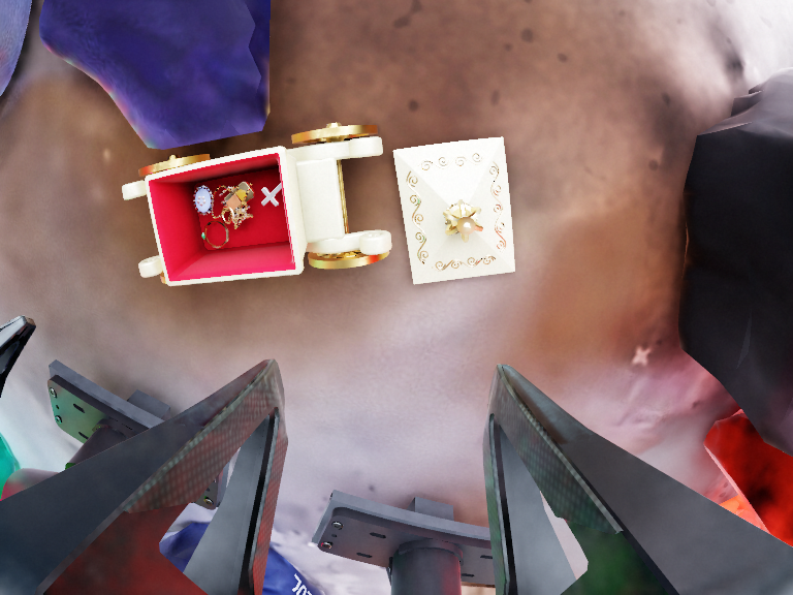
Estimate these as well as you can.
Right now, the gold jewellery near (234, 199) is 172 mm from the gripper tips.
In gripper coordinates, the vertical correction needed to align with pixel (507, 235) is 33 mm down.
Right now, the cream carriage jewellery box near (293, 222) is 127 mm from the gripper tips.
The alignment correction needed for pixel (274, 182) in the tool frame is 72 mm to the left and 13 mm up.
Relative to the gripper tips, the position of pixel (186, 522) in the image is lower.
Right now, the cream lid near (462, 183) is 189 mm from the gripper tips.
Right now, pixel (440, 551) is 287 mm from the gripper tips.
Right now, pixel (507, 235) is 205 mm from the gripper tips.
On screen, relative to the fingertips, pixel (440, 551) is lower.
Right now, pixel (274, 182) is 171 mm from the gripper tips.
